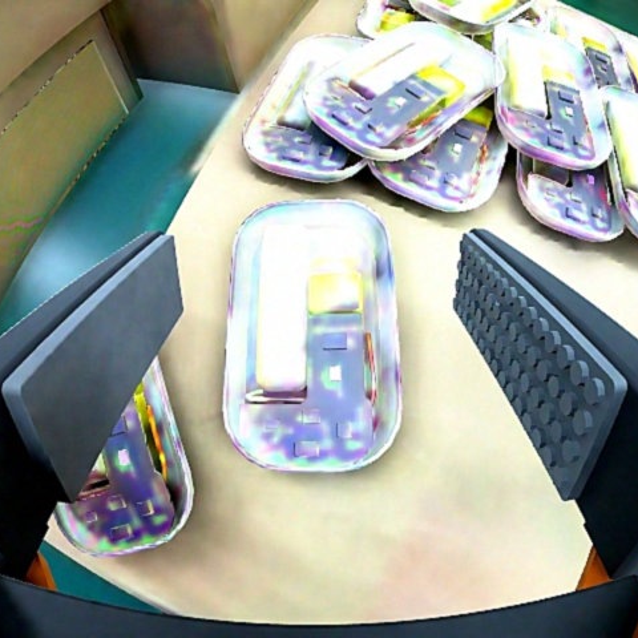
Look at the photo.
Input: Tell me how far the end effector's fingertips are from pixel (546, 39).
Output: 175 mm
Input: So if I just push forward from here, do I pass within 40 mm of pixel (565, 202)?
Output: no
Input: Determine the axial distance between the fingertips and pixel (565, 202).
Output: 45 mm
